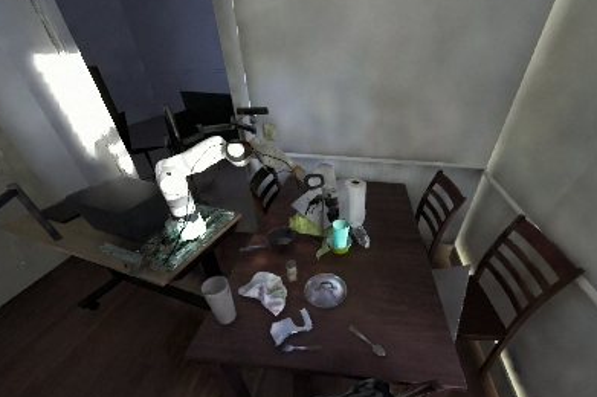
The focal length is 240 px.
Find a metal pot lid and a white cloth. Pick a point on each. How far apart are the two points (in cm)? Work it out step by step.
Metal pot lid: pixel (327, 293), depth ≈ 110.1 cm
White cloth: pixel (266, 293), depth ≈ 104.1 cm
Gap in the image plane ≈ 25.9 cm
Depth gap = 110.1 − 104.1 = 6.0 cm
Straight-line distance = √(gap in the image plane² + depth gap²) = √(25.9² + 6.0²) = 26.6 cm
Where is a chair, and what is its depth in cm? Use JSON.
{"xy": [483, 321], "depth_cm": 134.5}
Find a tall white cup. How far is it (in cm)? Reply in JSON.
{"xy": [214, 286], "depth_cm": 94.4}
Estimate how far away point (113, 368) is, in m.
1.53
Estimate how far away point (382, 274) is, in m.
1.22
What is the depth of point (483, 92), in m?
1.60
